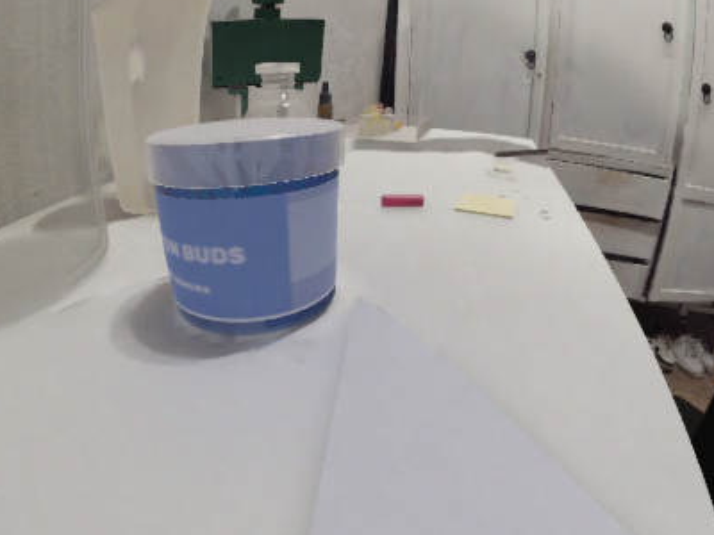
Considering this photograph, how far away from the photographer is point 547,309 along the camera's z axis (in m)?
0.183

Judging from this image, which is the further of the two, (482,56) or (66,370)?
(482,56)

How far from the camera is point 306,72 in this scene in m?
0.557

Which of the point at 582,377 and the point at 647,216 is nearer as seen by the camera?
the point at 582,377

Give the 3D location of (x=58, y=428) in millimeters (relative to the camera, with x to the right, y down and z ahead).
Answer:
(-97, 50, 111)

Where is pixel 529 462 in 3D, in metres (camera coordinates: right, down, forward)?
(0.045, 0.052, 0.102)

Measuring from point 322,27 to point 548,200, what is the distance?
1.246 ft

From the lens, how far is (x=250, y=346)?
0.158 m

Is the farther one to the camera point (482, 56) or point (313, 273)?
point (482, 56)

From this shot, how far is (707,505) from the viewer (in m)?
0.079

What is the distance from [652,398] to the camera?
12.4 centimetres

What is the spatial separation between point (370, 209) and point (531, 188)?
0.616 feet

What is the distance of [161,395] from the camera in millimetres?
130

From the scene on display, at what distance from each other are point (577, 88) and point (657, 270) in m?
0.681

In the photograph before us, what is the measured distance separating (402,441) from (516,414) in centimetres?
3.9

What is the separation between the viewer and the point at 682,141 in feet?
3.573

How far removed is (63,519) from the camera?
0.267 feet

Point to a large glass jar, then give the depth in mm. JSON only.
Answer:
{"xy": [16, 132], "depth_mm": 149}
